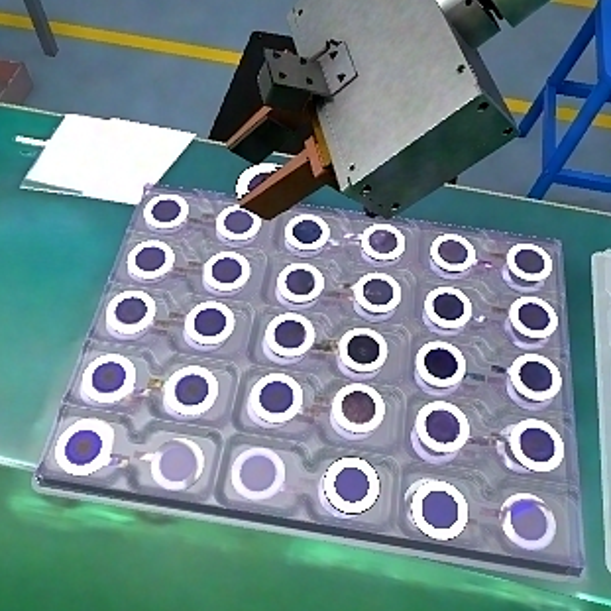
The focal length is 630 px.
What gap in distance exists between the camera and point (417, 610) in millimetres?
473

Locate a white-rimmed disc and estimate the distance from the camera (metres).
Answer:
[362,346], 0.541 metres

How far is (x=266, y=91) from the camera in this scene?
1.088ft

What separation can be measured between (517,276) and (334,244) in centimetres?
17.3

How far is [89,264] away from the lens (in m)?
0.61

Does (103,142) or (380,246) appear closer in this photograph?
(380,246)

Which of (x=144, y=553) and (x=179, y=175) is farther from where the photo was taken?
(x=179, y=175)

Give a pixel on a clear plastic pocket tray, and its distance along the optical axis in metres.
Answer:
[173,476], 0.486 metres

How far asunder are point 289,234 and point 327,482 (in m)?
0.23

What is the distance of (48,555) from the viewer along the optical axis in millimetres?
486

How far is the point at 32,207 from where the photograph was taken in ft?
2.12

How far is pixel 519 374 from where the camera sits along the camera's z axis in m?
0.53

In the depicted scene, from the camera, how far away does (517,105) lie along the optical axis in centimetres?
177.1

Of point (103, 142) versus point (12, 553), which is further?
point (103, 142)

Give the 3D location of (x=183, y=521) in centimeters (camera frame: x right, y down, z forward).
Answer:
(-9.5, 16.9, 50.0)

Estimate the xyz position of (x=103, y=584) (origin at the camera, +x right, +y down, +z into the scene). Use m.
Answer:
(-0.151, 0.207, 0.477)

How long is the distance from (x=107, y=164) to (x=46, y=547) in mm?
386

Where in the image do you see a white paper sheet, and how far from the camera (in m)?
(128, 154), 0.683 m

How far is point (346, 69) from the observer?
13.05 inches

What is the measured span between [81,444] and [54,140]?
366 millimetres
